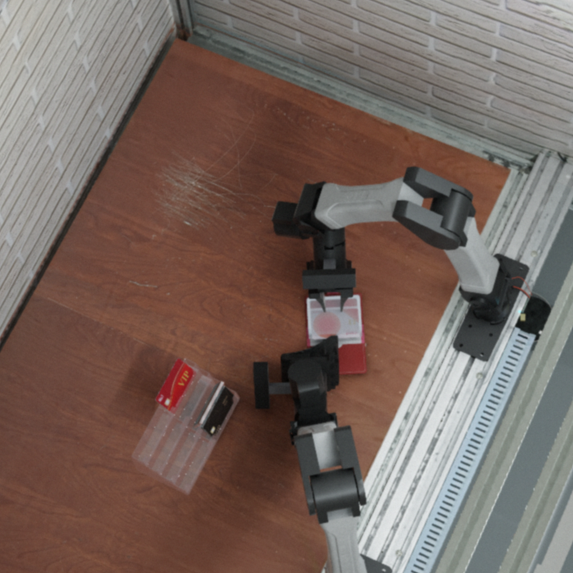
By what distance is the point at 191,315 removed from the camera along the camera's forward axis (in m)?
3.126

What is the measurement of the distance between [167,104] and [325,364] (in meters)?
0.630

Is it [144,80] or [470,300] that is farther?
[144,80]

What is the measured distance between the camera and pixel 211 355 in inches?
122.02

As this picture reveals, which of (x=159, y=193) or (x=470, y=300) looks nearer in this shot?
(x=470, y=300)

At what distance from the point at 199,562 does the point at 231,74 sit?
0.941 meters

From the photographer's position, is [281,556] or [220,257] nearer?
[281,556]

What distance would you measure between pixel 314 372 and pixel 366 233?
1.261 feet

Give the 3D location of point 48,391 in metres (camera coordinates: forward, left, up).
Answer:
(3.086, 0.429, -0.189)

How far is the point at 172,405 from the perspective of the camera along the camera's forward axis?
298.6 cm

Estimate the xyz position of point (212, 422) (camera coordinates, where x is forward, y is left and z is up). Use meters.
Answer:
(3.019, 0.131, -0.239)

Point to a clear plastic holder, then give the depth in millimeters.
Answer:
(153,456), 2968 millimeters

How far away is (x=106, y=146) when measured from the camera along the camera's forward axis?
3.269m

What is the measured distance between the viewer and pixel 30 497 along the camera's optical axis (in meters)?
3.020

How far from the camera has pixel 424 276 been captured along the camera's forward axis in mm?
3137

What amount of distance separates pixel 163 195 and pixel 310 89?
36.6cm

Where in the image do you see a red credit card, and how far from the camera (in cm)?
(177,384), 298.8 cm

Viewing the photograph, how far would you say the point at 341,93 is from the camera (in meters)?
3.330

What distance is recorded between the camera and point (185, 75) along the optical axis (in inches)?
129.65

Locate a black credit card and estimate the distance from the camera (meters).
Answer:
(217, 410), 3.025 meters
